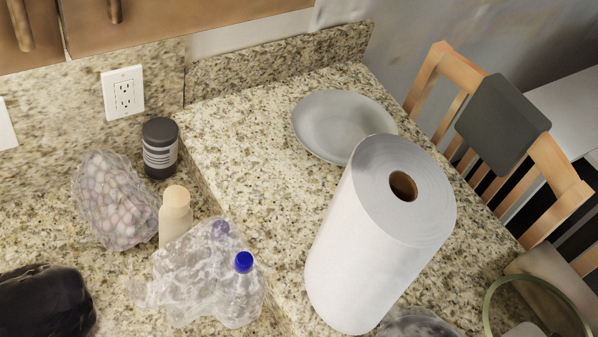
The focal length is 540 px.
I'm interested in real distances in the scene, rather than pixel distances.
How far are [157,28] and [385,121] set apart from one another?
0.708 m

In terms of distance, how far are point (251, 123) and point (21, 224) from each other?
0.474m

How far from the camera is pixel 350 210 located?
70.5cm

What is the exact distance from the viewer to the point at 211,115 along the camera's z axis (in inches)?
43.43

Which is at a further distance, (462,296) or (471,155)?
(471,155)

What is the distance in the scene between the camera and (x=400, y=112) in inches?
47.84

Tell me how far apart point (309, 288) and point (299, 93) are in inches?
18.49

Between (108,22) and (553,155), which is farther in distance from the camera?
(553,155)

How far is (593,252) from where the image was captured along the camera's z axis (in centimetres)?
108.9

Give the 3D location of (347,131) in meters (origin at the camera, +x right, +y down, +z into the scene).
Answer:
(0.102, -0.078, 1.141)

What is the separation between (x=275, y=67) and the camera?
116.0 centimetres

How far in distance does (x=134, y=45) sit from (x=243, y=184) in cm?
53.0

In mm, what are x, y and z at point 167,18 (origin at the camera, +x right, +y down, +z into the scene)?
(-122, -140, 506)

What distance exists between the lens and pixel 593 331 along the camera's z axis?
0.904m

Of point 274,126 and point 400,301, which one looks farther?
point 274,126

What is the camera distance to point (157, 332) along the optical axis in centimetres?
93.8

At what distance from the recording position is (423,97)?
135.3cm
